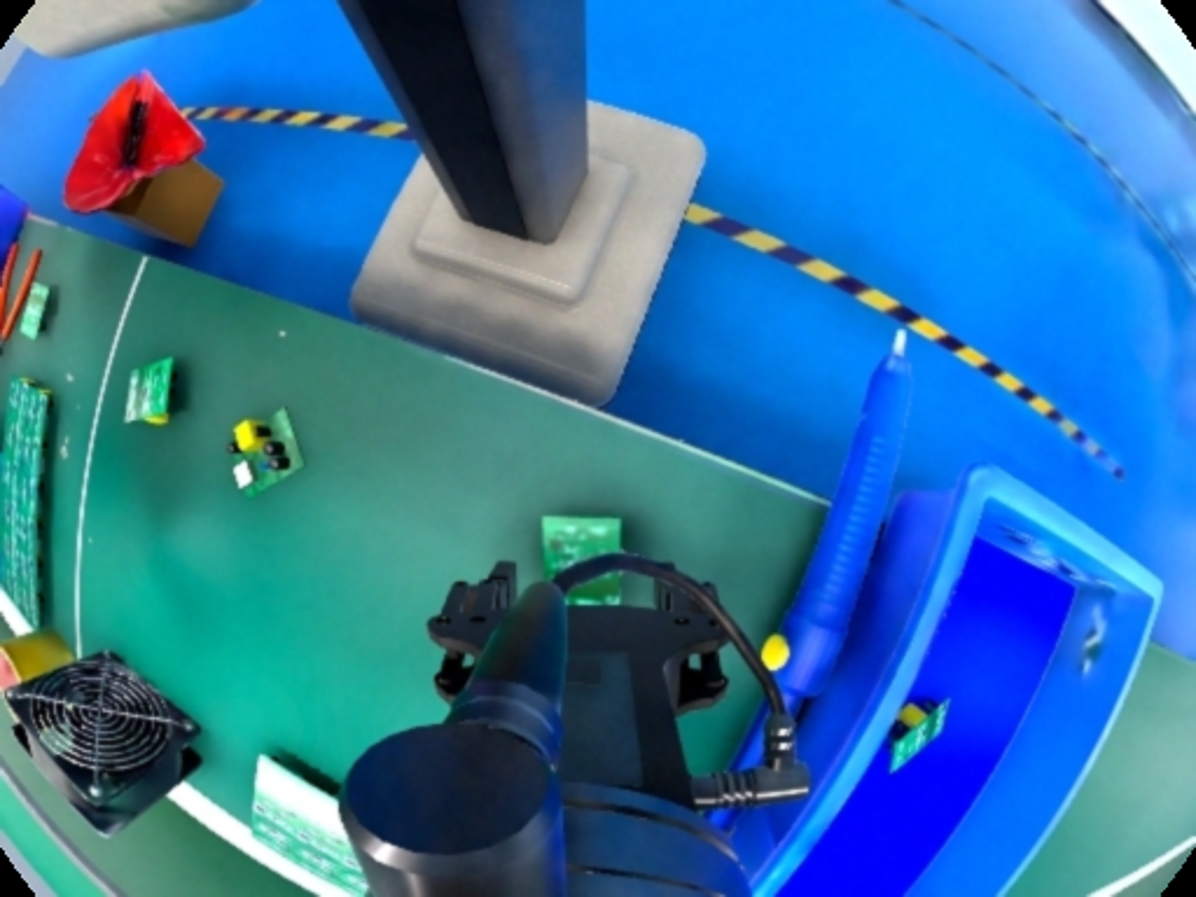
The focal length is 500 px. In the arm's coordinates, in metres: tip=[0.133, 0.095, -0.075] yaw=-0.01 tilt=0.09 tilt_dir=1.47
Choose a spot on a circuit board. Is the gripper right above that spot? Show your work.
Circuit board: at (276, 444)
Going straight down, the gripper lands at: (586, 573)
Error right in the image ≈ -0.169 m
Error up in the image ≈ 0.059 m
Image right, in the arm's axes = (cos(yaw), sin(yaw)) = (cos(-0.01), sin(-0.01)) = (1.000, -0.010)
Image up, in the arm's axes = (-sin(yaw), cos(yaw)) = (0.010, 1.000)
Move = error right × image right + error up × image up = -0.169 × (1.000, -0.010) + 0.059 × (0.010, 1.000) = (-0.168, 0.061) m
Target = tip + move = (0.133, 0.095) + (-0.168, 0.061) = (-0.035, 0.156) m
Distance to move = √((-0.168)² + 0.061²) = 0.179 m
Lined up (within 0.02 m)? 0.179 ≥ 0.02, so no
